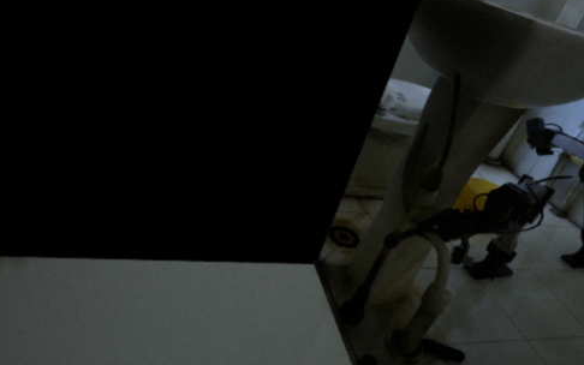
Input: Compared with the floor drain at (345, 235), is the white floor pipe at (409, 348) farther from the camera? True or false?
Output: False
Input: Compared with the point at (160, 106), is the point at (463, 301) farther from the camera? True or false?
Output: True
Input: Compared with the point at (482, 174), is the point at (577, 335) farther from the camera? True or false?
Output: False
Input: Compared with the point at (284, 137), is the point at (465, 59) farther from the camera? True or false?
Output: False
